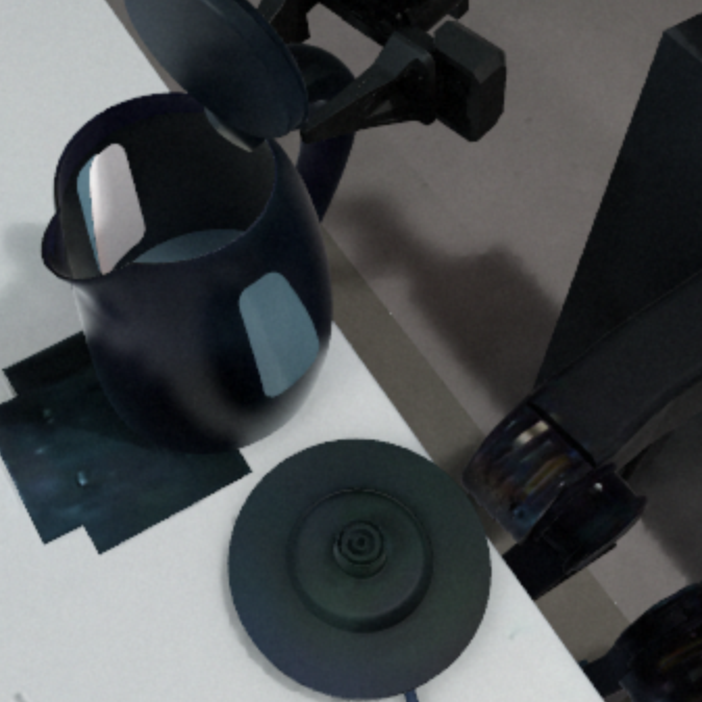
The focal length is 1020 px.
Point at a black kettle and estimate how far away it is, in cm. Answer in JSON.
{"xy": [207, 180], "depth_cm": 65.9}
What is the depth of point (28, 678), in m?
0.57
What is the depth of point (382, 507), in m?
0.60
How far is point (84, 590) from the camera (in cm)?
59.5
